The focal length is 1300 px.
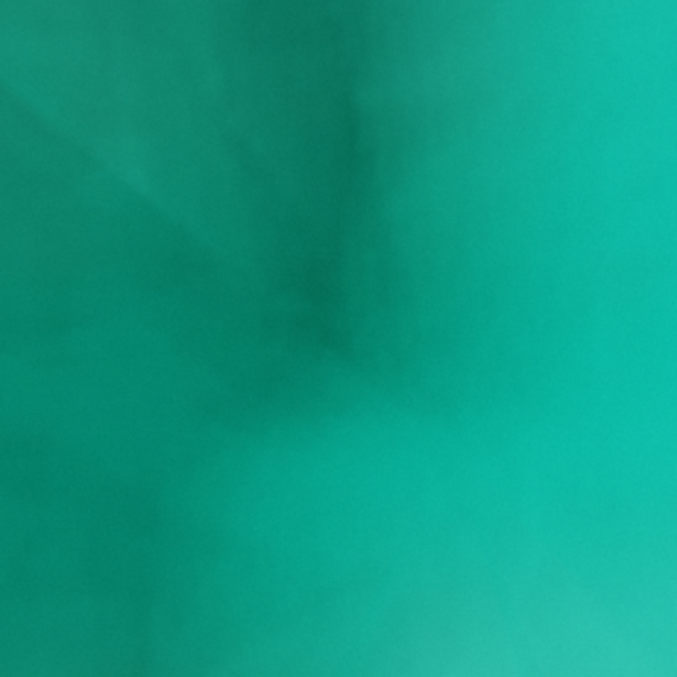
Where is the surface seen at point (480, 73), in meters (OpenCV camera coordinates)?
(0.004, -0.008, 0.039)

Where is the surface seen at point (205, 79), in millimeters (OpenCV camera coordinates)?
(-4, -8, 39)

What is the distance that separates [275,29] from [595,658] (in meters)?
0.03

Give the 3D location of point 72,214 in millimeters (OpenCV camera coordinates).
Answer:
(-8, -4, 41)

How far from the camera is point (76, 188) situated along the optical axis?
0.134 feet

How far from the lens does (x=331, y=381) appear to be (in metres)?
0.04

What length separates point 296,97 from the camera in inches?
1.55

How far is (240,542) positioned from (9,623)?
1.0 centimetres

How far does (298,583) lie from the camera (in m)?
0.05

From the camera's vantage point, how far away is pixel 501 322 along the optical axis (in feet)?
0.14

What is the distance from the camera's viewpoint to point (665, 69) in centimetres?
3.9

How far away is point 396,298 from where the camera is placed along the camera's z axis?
43 millimetres

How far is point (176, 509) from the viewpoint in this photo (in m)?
0.05

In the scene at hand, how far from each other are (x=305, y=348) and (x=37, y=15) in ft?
0.04

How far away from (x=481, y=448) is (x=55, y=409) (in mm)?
15

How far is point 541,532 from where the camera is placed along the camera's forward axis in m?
0.05
